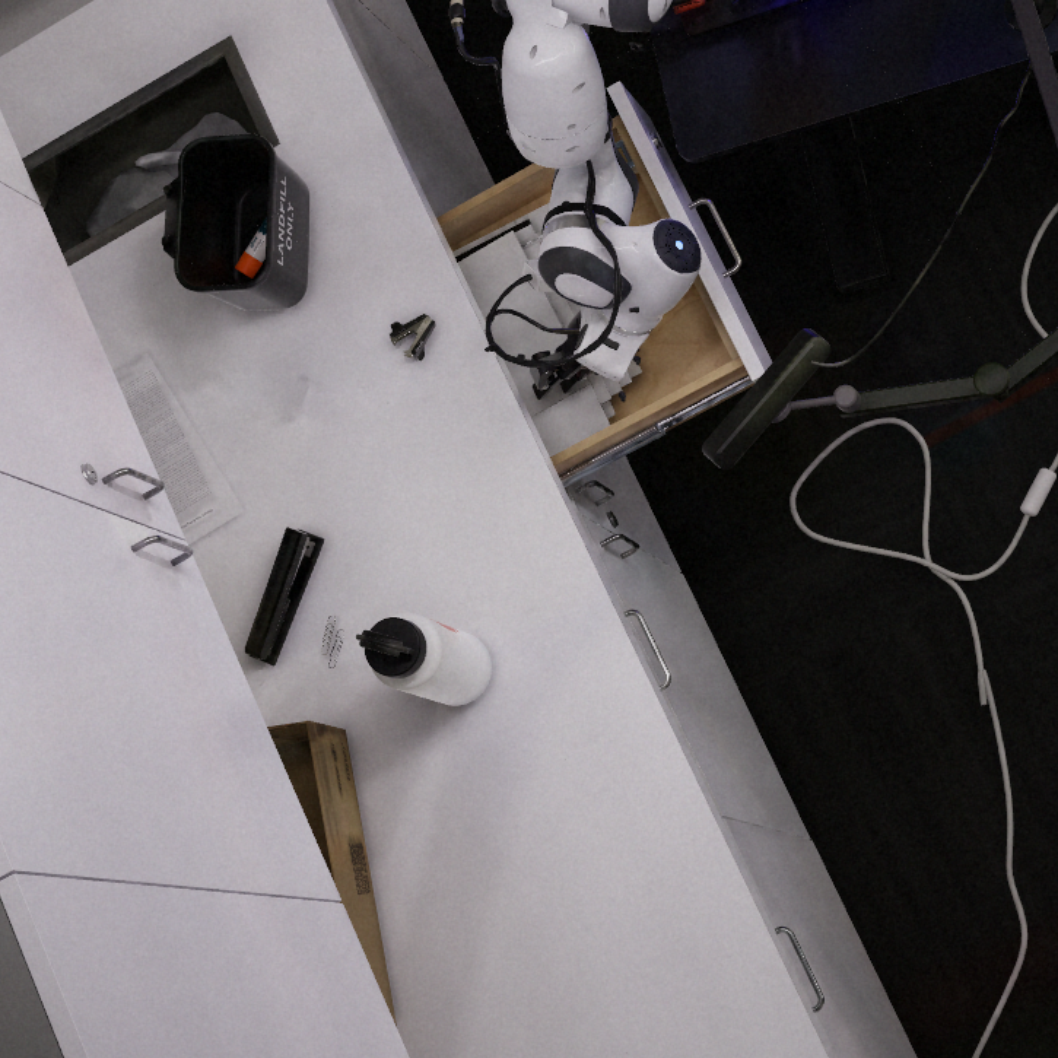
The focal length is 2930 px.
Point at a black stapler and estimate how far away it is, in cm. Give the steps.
Location: (279, 607)
Opposite edges: (258, 659), (306, 531)
Apparent size = sqrt((306 - 258)**2 + (659 - 531)**2) = 137 px
Actual size ~ 16.7 cm
Depth = focal length * actual size / apparent size = 2930 * 16.7 / 137 = 357.2 cm
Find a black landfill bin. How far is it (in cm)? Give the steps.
Location: (215, 174)
Opposite edges: (234, 306), (238, 134)
Apparent size = sqrt((238 - 234)**2 + (306 - 134)**2) = 172 px
Actual size ~ 21.4 cm
Depth = focal length * actual size / apparent size = 2930 * 21.4 / 172 = 364.5 cm
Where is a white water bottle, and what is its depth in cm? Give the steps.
Location: (397, 657)
Opposite edges: (411, 692), (435, 621)
Apparent size = sqrt((435 - 411)**2 + (692 - 621)**2) = 75 px
Actual size ~ 8.5 cm
Depth = focal length * actual size / apparent size = 2930 * 8.5 / 75 = 332.1 cm
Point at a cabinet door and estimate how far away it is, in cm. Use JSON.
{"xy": [72, 623], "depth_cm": 272.9}
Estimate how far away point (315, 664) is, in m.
3.590
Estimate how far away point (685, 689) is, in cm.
379.1
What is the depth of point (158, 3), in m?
3.793
